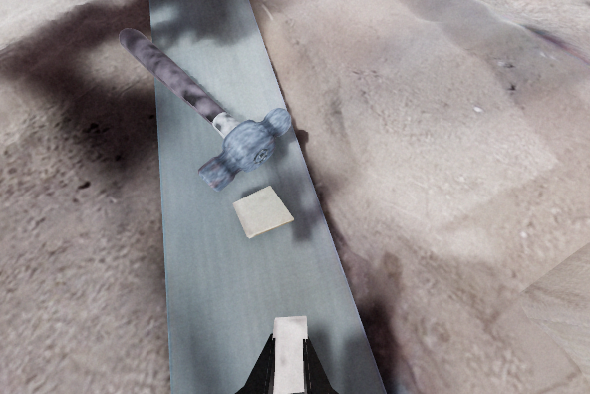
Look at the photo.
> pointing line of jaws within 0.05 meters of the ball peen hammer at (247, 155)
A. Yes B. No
B. No
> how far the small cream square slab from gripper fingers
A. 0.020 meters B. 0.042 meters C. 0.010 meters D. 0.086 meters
D. 0.086 meters
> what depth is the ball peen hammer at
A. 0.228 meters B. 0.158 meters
B. 0.158 meters
